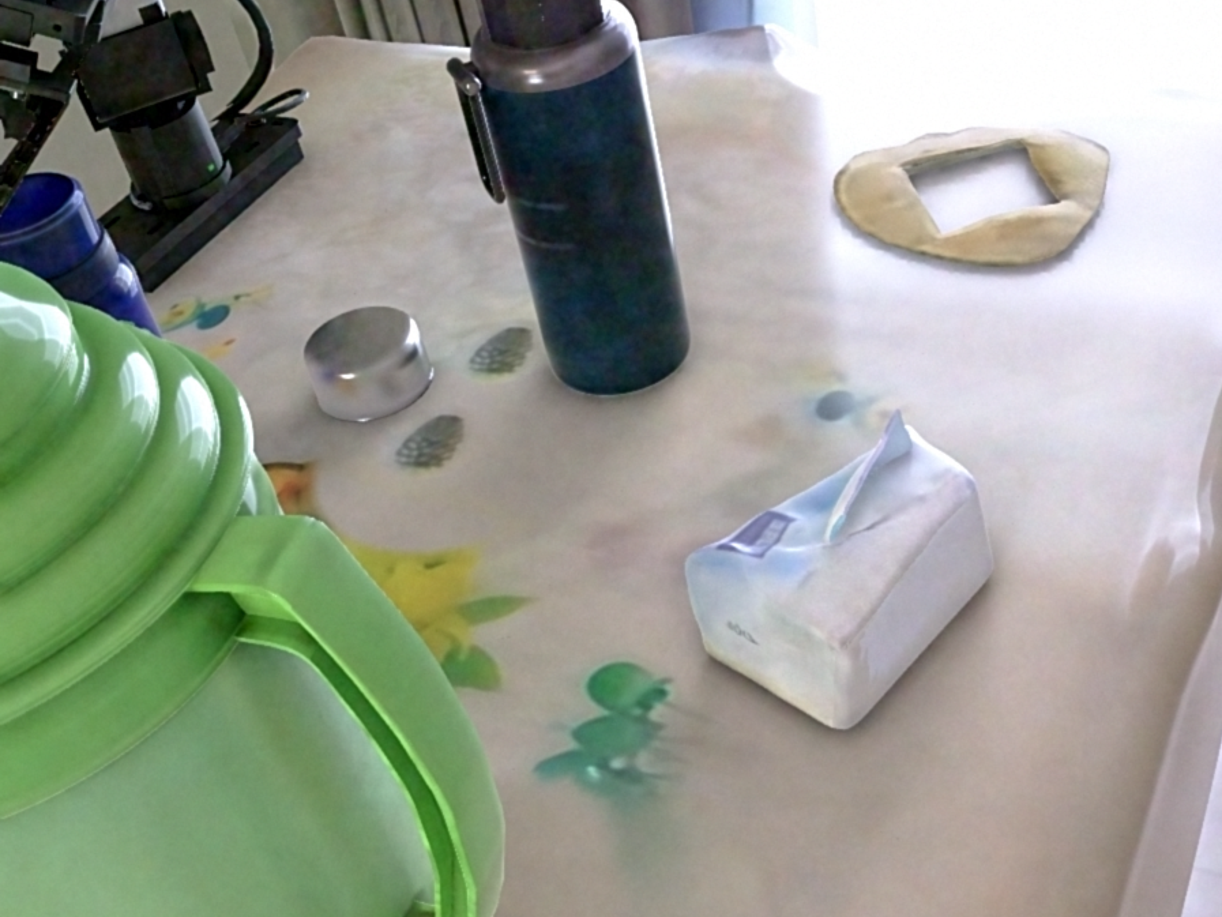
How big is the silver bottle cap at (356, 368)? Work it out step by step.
Physical span: about 6.9 cm
Edge pixels: (312, 385), (423, 343)
Span in pixels = sqrt((423 - 312)^2 + (385 - 343)^2) = 119 px
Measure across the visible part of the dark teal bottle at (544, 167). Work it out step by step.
Physical span: about 9.5 cm
Edge pixels: (483, 186), (655, 133)
Span in pixels = sqrt((655 - 483)^2 + (186 - 133)^2) = 180 px
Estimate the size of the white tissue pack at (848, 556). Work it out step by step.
Physical span: about 13.5 cm
Edge pixels: (742, 674), (942, 452)
Span in pixels = sqrt((942 - 742)^2 + (674 - 452)^2) = 299 px
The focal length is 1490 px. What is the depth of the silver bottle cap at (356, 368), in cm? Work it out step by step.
Distance from the camera = focal length * physical span / span in pixels = 1490 * 6.9 / 119 = 86.4 cm
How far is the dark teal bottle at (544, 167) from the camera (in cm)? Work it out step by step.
Distance from the camera = focal length * physical span / span in pixels = 1490 * 9.5 / 180 = 78.6 cm
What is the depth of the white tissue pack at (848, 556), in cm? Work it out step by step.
Distance from the camera = focal length * physical span / span in pixels = 1490 * 13.5 / 299 = 67.3 cm
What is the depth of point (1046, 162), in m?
0.946
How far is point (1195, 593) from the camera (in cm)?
67.2
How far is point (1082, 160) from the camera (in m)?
0.948
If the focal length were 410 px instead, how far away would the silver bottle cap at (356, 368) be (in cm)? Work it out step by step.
Distance from the camera = focal length * physical span / span in pixels = 410 * 6.9 / 119 = 23.8 cm
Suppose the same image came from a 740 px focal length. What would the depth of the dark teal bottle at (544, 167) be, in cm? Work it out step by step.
Distance from the camera = focal length * physical span / span in pixels = 740 * 9.5 / 180 = 39.1 cm
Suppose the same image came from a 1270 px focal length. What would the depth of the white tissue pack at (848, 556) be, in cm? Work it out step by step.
Distance from the camera = focal length * physical span / span in pixels = 1270 * 13.5 / 299 = 57.3 cm
